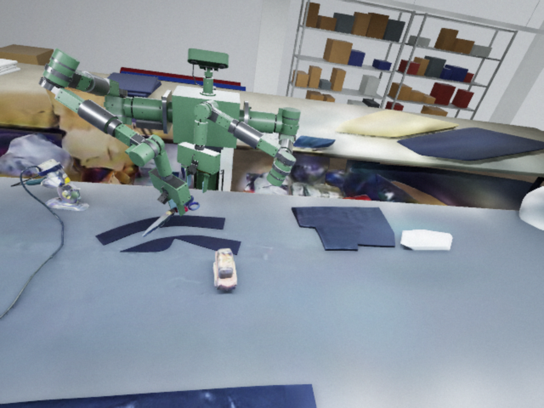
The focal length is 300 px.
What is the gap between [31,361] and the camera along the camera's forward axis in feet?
2.411

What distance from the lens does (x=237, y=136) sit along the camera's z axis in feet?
3.429

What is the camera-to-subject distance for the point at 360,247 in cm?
129.9

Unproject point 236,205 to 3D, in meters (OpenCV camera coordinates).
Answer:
(-0.166, 0.006, 1.427)

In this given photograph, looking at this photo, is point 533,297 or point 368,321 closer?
point 368,321

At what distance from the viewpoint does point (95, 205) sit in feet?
4.168

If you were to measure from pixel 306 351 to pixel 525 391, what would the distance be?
2.083 ft

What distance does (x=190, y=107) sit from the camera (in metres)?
1.226

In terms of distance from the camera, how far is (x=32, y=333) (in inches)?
31.15

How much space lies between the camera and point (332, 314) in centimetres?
98.4

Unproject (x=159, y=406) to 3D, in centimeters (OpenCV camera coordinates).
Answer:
(-25.2, 45.4, 67.8)

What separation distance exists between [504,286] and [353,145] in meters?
1.608

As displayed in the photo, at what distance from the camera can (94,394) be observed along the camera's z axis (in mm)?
697

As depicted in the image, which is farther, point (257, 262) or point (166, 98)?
point (166, 98)

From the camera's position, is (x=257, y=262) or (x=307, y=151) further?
(x=307, y=151)

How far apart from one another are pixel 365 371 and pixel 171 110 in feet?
3.836

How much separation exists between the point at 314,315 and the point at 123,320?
0.570 m
